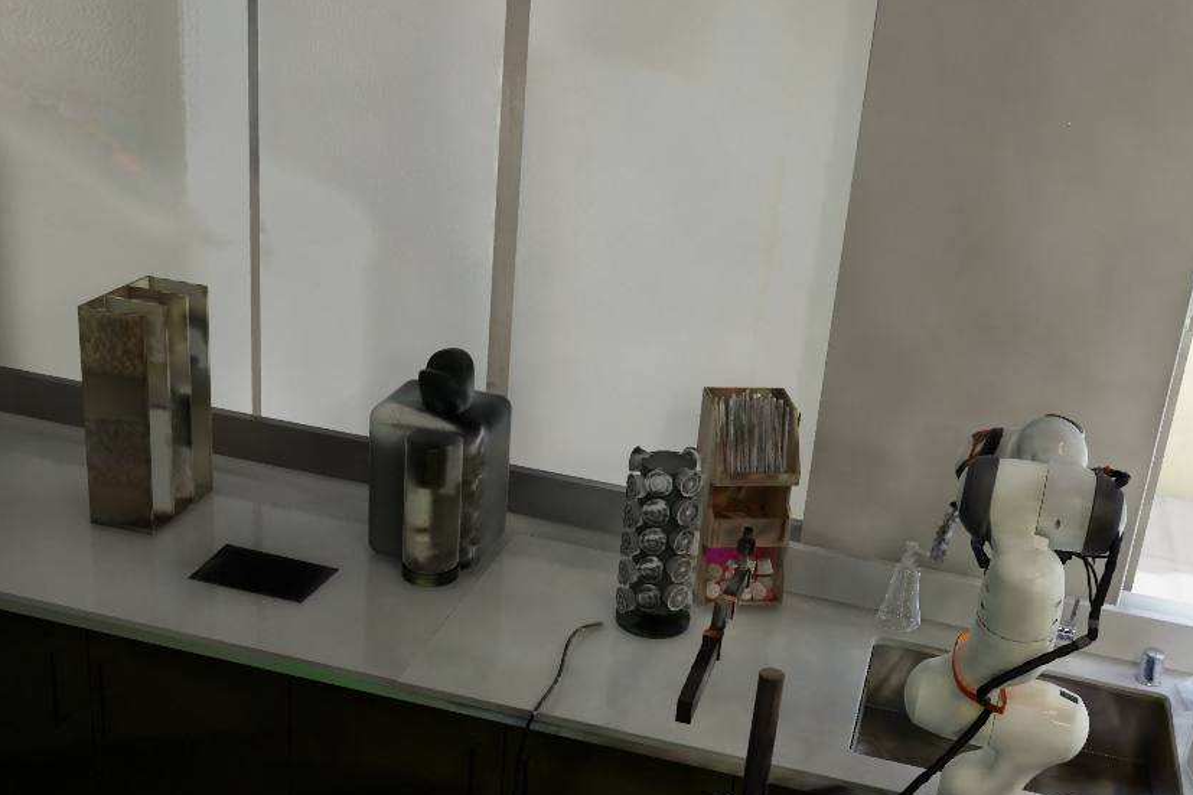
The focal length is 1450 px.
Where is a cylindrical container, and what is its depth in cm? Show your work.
Position in the image: (436, 534)
Edges: (429, 573), (435, 431)
Apparent size = √((435 − 429)² + (573 − 431)²) = 142 px
True size ≈ 28.5 cm
Distance from the camera = focal length × true size / apparent size = 1450 × 28.5 / 142 = 291.0 cm
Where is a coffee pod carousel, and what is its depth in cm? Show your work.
Position in the image: (655, 512)
Edges: (651, 638), (669, 450)
Apparent size = √((669 − 651)² + (638 − 450)²) = 189 px
True size ≈ 36.2 cm
Distance from the camera = focal length × true size / apparent size = 1450 × 36.2 / 189 = 277.7 cm
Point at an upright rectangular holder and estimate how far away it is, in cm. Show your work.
Position in the image: (166, 403)
Edges: (142, 277), (149, 535)
Apparent size = √((149 − 142)² + (535 − 277)²) = 258 px
True size ≈ 53.0 cm
Distance from the camera = focal length × true size / apparent size = 1450 × 53.0 / 258 = 297.9 cm
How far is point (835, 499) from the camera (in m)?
2.907
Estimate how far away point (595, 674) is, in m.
2.615
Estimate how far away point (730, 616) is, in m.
2.294
